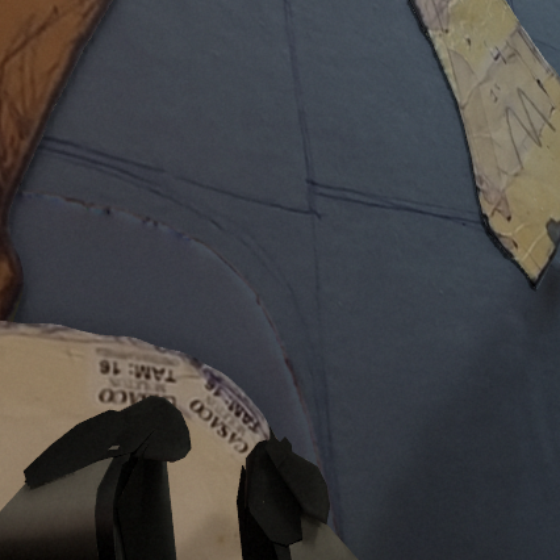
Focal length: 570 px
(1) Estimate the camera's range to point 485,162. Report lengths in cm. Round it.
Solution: 36 centimetres
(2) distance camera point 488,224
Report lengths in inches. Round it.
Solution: 13 inches
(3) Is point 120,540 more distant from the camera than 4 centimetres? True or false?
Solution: true
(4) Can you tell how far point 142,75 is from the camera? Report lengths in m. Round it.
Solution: 0.26 metres
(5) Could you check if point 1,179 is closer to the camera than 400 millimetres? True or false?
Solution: true
